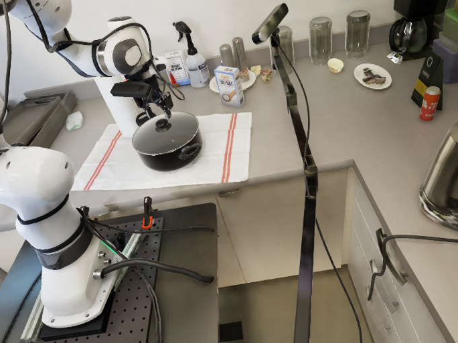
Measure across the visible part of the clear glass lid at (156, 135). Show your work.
True size ≈ 24.6 cm
Edge pixels: (132, 144), (198, 122)
Apparent size = √((198 − 132)² + (144 − 122)²) = 70 px
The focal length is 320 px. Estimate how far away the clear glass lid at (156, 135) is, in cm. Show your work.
Depth = focal length × true size ÷ apparent size = 320 × 24.6 ÷ 70 = 112.5 cm
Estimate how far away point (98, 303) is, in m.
0.728
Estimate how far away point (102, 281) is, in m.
0.763
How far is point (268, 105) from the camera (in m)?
1.359
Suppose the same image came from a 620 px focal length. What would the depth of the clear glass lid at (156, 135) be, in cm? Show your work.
Depth = focal length × true size ÷ apparent size = 620 × 24.6 ÷ 70 = 217.9 cm
